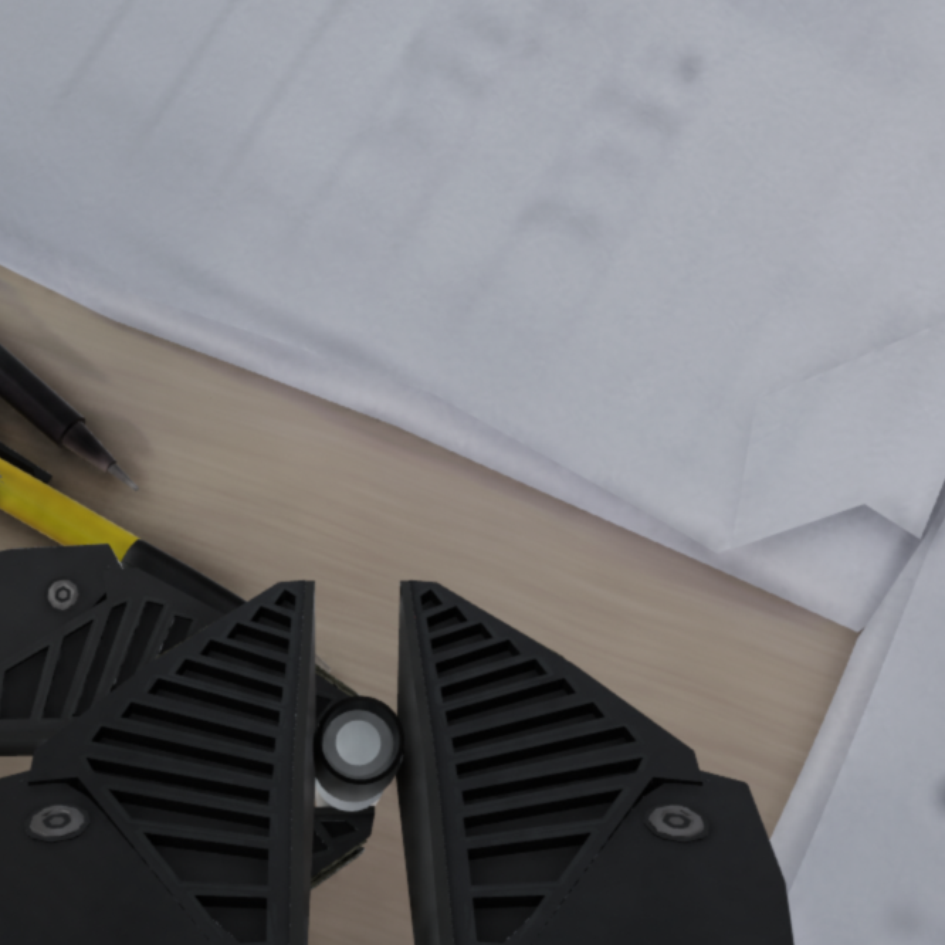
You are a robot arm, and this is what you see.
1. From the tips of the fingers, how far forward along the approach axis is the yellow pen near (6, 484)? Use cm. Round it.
roughly 18 centimetres
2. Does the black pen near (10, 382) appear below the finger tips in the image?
no
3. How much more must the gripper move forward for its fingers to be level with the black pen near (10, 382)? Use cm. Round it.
roughly 20 centimetres
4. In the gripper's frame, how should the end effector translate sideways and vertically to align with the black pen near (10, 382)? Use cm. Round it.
left 8 centimetres, then down 2 centimetres
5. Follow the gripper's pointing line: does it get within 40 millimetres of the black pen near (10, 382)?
no
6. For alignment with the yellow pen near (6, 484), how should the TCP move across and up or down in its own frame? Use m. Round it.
left 0.08 metres, then down 0.04 metres
